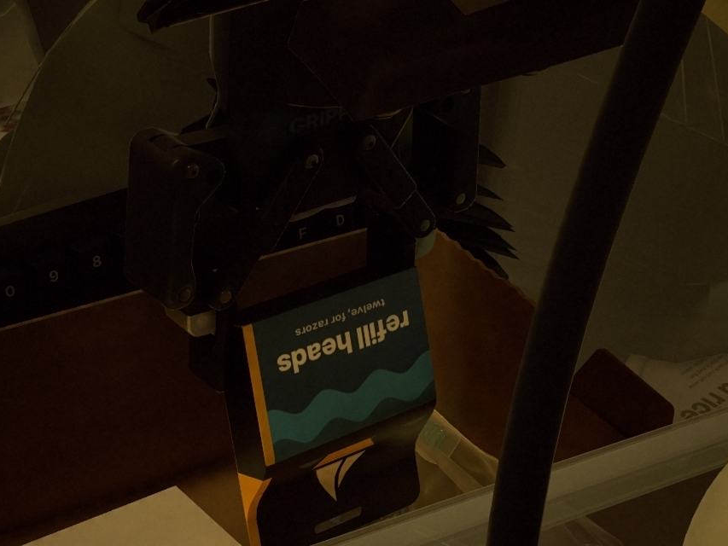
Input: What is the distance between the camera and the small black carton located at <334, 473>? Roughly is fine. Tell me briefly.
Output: Its depth is about 79 cm.
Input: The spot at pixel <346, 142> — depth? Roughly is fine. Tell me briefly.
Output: Roughly 73 cm from the viewpoint.
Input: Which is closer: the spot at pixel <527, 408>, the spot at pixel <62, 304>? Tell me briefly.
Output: Pretty sure it's the spot at pixel <527, 408>.
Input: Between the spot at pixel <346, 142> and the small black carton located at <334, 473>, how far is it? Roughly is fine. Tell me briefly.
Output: Just about 14 cm.
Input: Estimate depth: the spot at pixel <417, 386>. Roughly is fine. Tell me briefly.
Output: Around 79 cm.
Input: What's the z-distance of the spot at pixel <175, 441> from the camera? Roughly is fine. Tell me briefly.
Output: That's 84 cm.
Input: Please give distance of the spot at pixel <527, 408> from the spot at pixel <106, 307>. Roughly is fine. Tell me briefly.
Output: approx 49 cm
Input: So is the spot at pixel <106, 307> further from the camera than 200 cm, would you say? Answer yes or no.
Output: no
